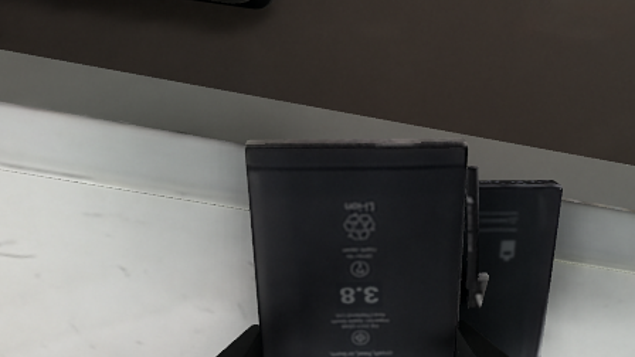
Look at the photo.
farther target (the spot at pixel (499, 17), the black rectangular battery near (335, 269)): spot at pixel (499, 17)
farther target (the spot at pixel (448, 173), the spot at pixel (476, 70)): spot at pixel (476, 70)
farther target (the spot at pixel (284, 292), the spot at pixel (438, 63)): spot at pixel (438, 63)
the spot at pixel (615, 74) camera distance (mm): 794
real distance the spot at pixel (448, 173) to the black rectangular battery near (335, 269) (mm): 31
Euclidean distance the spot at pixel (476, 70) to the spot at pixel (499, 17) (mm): 104
